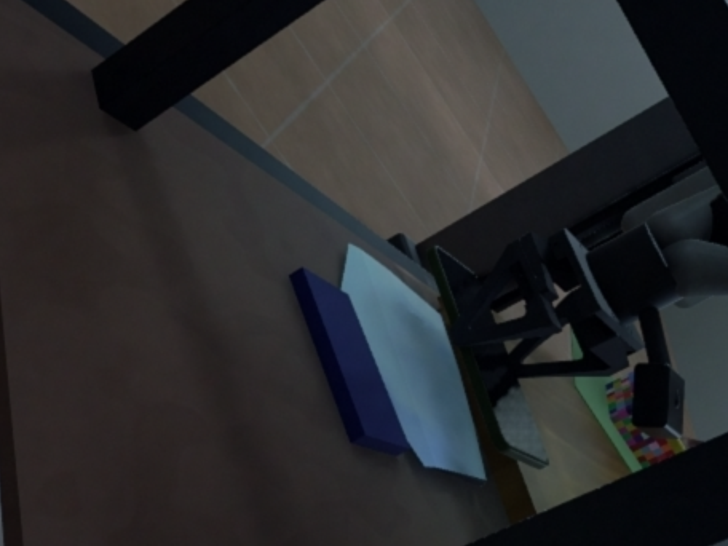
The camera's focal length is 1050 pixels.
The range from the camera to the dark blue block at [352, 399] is 61.0cm.
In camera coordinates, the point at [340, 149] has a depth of 243.4cm.
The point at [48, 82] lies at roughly 51.7cm from the camera.
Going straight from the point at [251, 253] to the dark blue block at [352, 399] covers 10.5cm.
